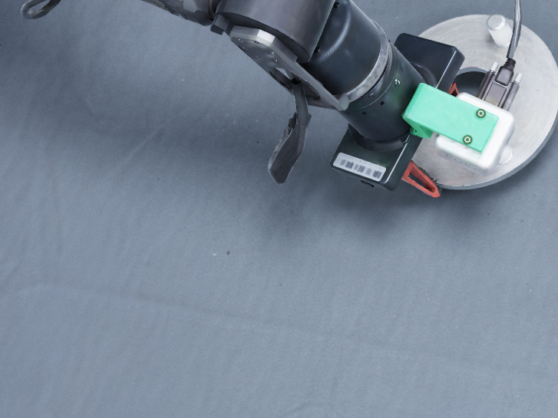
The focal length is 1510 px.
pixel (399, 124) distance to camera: 1.00 m.
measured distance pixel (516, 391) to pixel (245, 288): 0.21 m.
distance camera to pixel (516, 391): 1.03 m.
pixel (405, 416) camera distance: 1.03 m.
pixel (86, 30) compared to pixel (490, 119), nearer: Pixel (490, 119).
